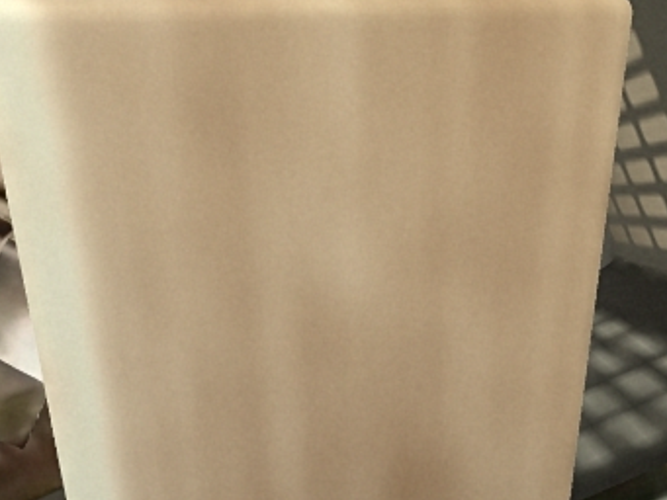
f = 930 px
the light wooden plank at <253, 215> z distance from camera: 0.074 m
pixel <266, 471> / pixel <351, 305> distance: 0.019 m
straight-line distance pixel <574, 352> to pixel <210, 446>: 0.033 m
